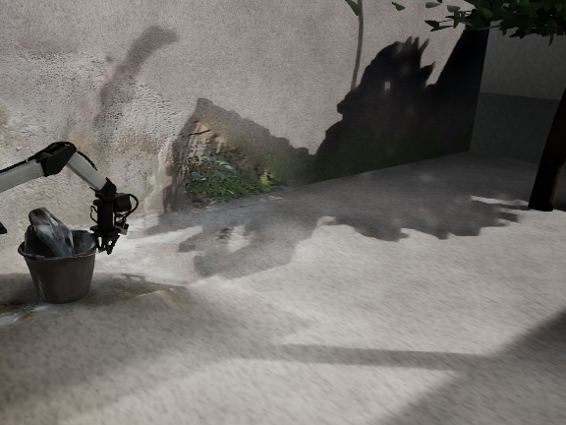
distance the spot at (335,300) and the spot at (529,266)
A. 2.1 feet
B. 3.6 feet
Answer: B.
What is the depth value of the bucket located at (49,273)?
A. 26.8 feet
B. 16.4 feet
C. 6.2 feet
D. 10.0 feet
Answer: C.
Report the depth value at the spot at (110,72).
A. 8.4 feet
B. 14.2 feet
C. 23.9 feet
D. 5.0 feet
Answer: A.
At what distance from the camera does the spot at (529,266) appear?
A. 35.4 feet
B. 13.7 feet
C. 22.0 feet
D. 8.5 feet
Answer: D.
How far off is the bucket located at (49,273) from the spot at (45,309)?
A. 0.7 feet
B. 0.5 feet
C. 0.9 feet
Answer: B.
